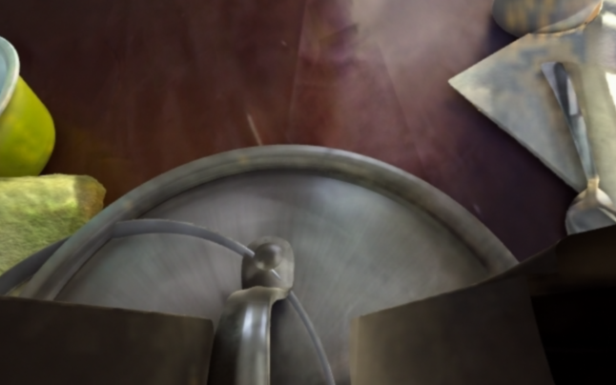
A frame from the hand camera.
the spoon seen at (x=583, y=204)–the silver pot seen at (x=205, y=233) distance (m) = 0.205
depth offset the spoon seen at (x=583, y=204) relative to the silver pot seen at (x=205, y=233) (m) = 0.061
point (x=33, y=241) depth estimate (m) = 0.195
